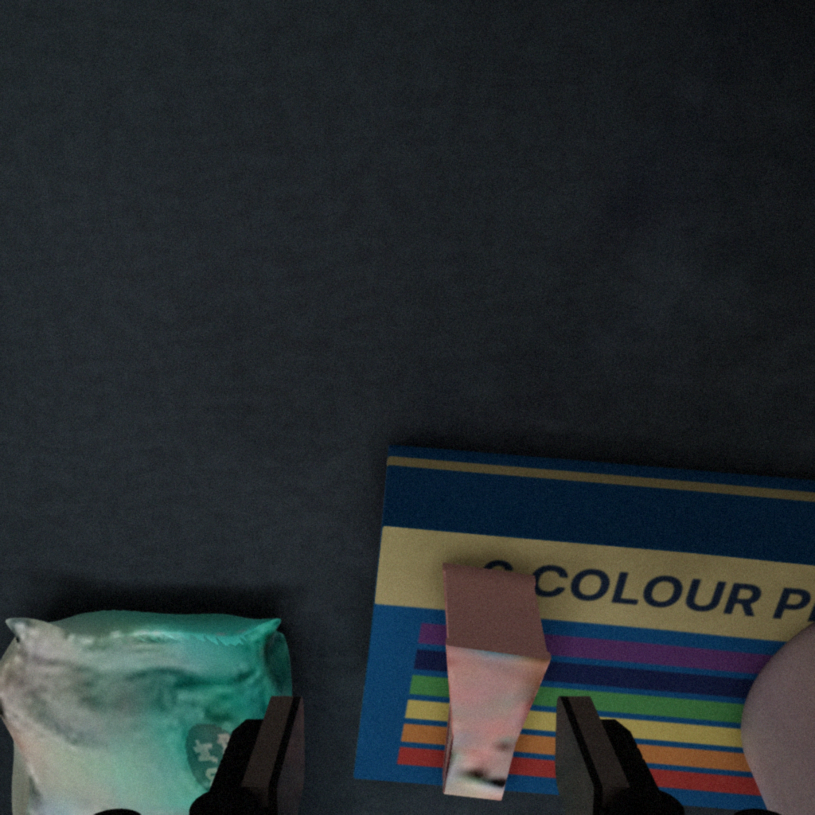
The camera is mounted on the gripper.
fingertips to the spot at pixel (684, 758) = right 8 centimetres, then down 5 centimetres, then forward 7 centimetres
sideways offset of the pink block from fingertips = right 2 centimetres
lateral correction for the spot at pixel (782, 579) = right
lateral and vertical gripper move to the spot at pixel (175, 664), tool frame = left 8 centimetres, then down 3 centimetres
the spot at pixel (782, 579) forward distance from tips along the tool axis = 5 centimetres
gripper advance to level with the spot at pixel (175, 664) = 9 centimetres
